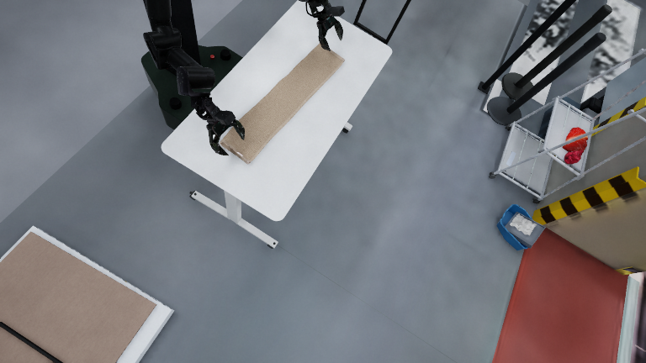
The white rectangular block at (153, 323): more than 10 feet from the lens or not?

Nope

From the camera's point of view, is the long brown towel at (321, 63) or the blue bin at (502, 225) farther away?

blue bin

Order the rack at (534, 156) and the brown board at (58, 313) by distance to the camera: which is closest?

brown board

What depth would a depth sensor at the camera report for the black rod at (34, 345) in feet? Digits only.

5.5

Give me the direct distance from the blue bin at (502, 225) to the brown board at (58, 313). Give it in feet. Digits only.

8.9

which is deeper the spot at pixel (420, 102) or the spot at pixel (256, 260)

spot at pixel (420, 102)

